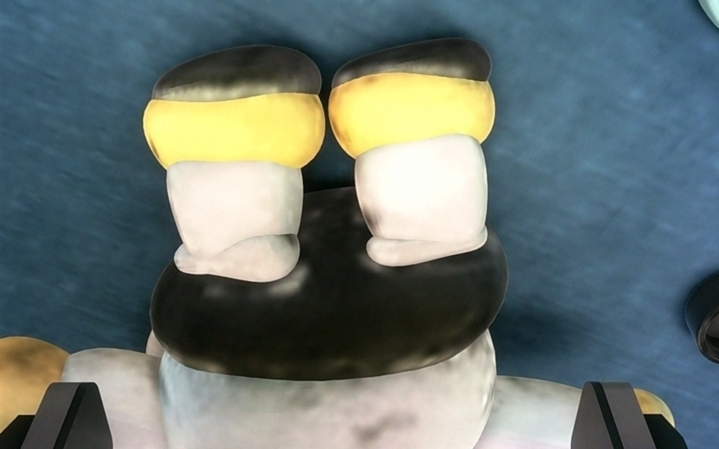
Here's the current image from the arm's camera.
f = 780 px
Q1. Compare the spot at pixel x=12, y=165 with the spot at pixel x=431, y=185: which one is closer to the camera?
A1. The spot at pixel x=431, y=185.

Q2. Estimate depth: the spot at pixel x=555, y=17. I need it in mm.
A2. 175 mm.

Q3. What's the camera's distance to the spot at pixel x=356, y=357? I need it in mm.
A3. 158 mm.

